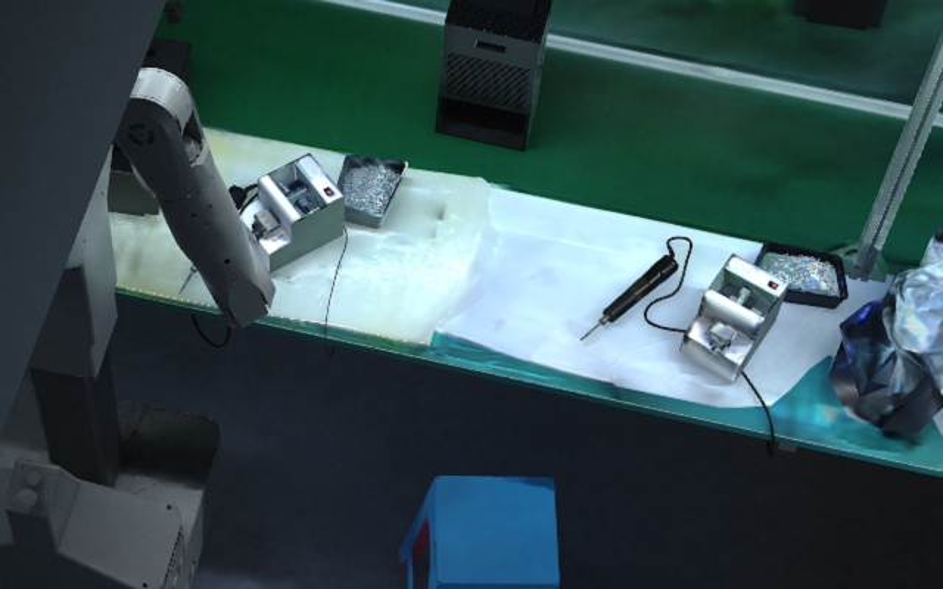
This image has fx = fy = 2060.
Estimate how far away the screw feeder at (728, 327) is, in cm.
402.8
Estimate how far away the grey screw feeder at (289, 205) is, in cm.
421.3
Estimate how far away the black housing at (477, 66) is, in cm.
418.1
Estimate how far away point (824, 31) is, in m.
4.60
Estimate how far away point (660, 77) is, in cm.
449.4
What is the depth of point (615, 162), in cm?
435.5
